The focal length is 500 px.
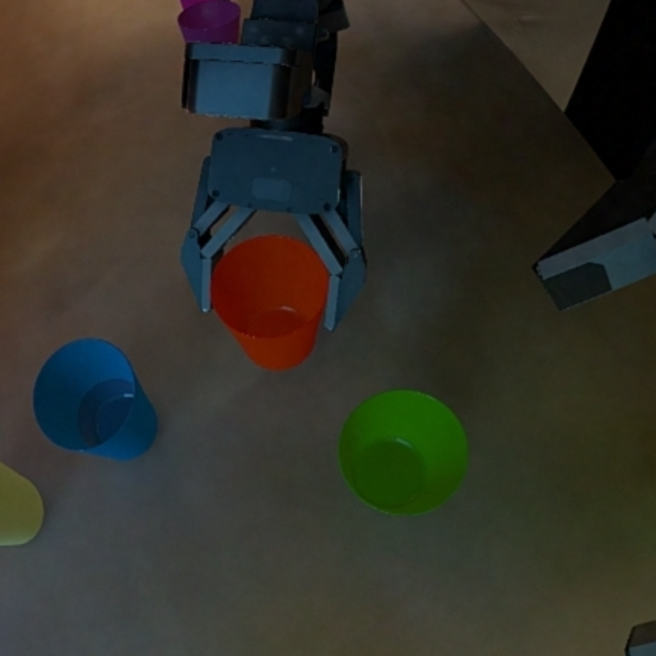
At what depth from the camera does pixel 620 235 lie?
12.5cm

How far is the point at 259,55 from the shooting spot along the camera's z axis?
16.4 cm

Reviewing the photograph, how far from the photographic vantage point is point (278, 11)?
0.729 ft

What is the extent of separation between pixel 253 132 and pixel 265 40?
0.188 ft

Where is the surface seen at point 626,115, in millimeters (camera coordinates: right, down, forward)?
(359, -248, 485)

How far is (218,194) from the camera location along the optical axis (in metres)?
0.289

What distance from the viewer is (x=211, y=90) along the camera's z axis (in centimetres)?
17.3

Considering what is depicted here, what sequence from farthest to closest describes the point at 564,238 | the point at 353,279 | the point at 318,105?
the point at 353,279 → the point at 318,105 → the point at 564,238

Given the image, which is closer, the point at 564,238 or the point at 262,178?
the point at 564,238

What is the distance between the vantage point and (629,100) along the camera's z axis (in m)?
0.470

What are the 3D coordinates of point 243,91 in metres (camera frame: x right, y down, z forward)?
(-0.034, -0.088, 0.172)

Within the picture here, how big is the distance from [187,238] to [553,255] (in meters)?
0.241

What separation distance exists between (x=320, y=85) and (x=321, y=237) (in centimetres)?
11.3

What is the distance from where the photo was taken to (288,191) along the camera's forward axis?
11.07 inches

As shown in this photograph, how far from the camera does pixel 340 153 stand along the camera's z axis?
10.61 inches

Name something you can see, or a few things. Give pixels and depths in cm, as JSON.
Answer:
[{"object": "blue plastic cup", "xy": [82, 382], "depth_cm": 35.2}, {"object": "orange plastic cup", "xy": [287, 317], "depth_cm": 40.6}, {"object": "green plastic cup", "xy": [397, 476], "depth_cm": 36.4}]

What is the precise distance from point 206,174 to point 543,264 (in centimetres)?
22.9
